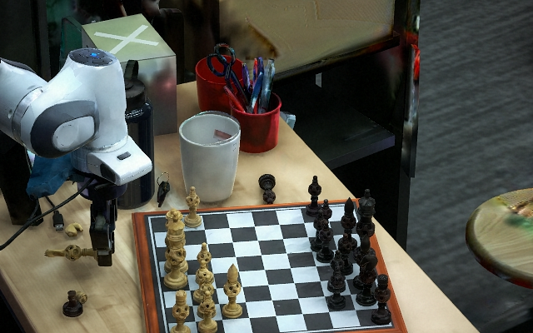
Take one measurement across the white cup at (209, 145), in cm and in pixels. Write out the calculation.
Actual size ≈ 15.1 cm
Endpoints: (209, 110), (209, 202)
Size in the image = 202 − 110 = 92 px
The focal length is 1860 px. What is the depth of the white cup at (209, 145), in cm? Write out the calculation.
Depth = focal length × actual size ÷ size in the image = 1860 × 15.1 ÷ 92 = 305.3 cm
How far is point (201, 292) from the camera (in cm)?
271.2
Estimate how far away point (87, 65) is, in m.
2.637
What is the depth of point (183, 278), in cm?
279.5
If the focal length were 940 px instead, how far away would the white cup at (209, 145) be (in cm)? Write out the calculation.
Depth = focal length × actual size ÷ size in the image = 940 × 15.1 ÷ 92 = 154.3 cm
